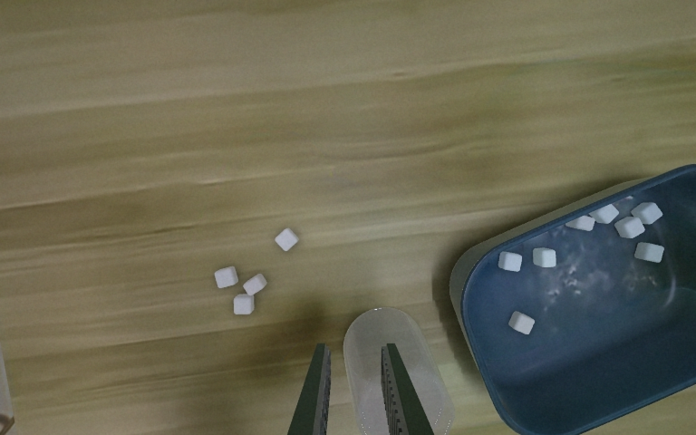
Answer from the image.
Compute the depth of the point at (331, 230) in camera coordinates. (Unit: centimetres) about 27.6cm
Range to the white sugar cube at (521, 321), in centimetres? about 27.1cm
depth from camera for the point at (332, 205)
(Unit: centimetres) about 27.5cm
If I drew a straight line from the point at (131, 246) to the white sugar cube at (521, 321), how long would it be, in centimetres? about 37.3cm
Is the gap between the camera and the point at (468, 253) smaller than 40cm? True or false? true
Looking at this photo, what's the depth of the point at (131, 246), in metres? about 0.271m
